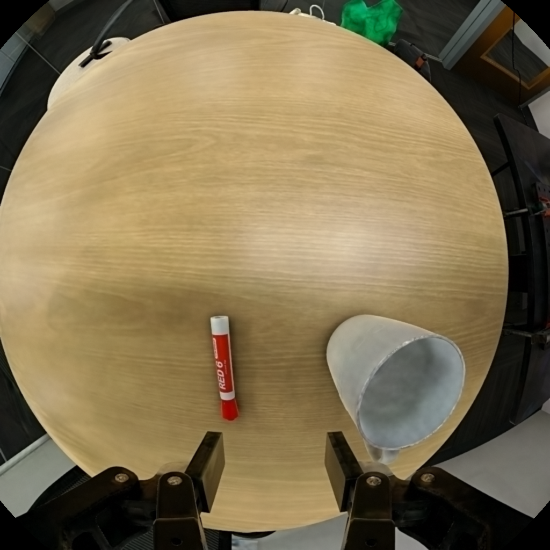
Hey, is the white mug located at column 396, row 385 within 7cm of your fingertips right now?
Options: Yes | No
No
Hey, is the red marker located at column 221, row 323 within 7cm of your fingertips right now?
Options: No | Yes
No
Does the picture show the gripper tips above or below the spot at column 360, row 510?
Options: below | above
above
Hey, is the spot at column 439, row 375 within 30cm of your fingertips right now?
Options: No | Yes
Yes
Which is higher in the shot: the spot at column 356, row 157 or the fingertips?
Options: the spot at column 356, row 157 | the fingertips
the spot at column 356, row 157
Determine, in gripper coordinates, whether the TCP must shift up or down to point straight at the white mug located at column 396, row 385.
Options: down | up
down
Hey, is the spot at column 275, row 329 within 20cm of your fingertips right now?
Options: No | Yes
Yes
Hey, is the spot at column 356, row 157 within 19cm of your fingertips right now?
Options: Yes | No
No
